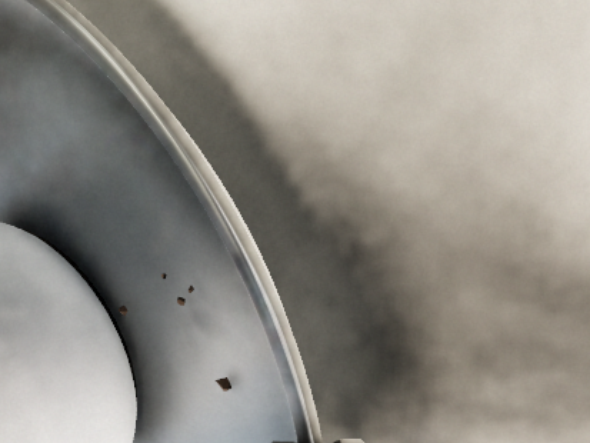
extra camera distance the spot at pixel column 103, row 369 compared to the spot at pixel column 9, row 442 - 2 centimetres
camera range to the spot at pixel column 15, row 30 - 14 centimetres
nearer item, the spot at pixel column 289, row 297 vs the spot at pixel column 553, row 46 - the spot at pixel column 553, row 46
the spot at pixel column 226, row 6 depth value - 12 centimetres
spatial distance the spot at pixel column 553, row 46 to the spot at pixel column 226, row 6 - 6 centimetres
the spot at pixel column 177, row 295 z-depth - 14 centimetres
